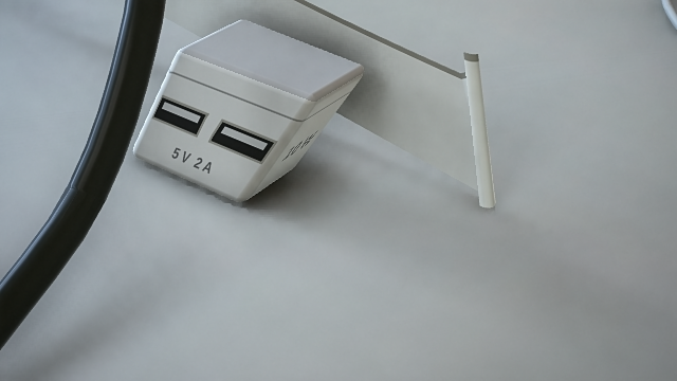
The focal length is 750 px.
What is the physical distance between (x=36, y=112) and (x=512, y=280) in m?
0.119

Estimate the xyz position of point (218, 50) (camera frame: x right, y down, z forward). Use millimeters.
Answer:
(-26, -30, 161)

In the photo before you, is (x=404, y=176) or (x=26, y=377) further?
(x=404, y=176)

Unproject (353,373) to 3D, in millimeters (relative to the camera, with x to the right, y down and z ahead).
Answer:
(3, 32, 129)

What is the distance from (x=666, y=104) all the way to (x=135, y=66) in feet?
0.540

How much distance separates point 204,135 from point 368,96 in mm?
40

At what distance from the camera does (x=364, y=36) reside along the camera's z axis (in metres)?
0.169

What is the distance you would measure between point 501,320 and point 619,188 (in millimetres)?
60

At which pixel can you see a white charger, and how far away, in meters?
(235,93), 0.157 meters

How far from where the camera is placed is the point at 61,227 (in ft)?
0.377

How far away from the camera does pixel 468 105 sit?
0.166 metres

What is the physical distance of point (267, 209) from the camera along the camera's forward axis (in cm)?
16.2

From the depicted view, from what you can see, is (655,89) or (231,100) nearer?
(231,100)

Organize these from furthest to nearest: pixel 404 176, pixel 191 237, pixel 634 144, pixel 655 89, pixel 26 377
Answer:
pixel 655 89 > pixel 634 144 > pixel 404 176 > pixel 191 237 > pixel 26 377

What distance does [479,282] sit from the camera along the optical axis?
151mm

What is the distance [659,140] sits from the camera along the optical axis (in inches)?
8.00

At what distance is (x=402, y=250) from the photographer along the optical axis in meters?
0.156

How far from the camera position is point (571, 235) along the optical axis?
16.6 cm
